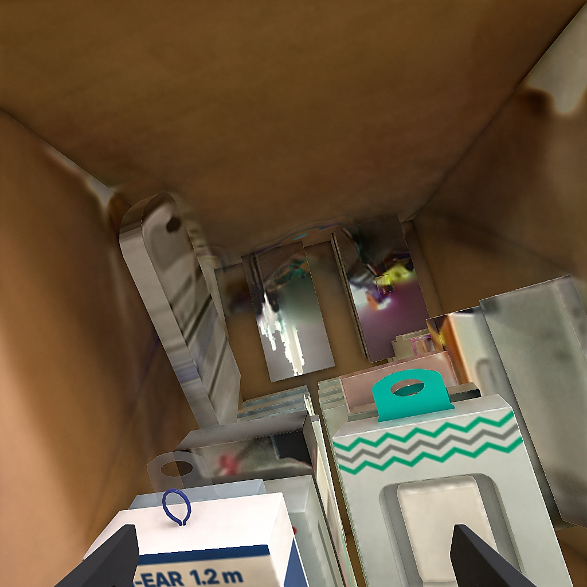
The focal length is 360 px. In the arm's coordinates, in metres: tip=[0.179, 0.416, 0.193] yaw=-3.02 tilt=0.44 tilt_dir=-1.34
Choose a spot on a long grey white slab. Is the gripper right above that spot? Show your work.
Long grey white slab: at (192, 352)
Where the gripper would land: (303, 445)
Offset right in the picture ~ -0.075 m
Offset up in the picture ~ 0.056 m
Picture right, in the arm's axes = (cos(yaw), sin(yaw)) = (cos(-3.02), sin(-3.02)) = (-0.993, -0.121)
Picture up, in the arm's axes = (-sin(yaw), cos(yaw)) = (0.121, -0.993)
Move = offset right * picture right + offset up * picture up = -0.075 * (-0.993, -0.121) + 0.056 * (0.121, -0.993) = (0.081, -0.047) m
Target = tip + move = (0.179, 0.416) + (0.081, -0.047) = (0.260, 0.369) m
Distance to move = sqrt(0.081**2 + (-0.047)**2) = 0.094 m
Lined up (within 0.02 m)? 0.094 >= 0.02, so no
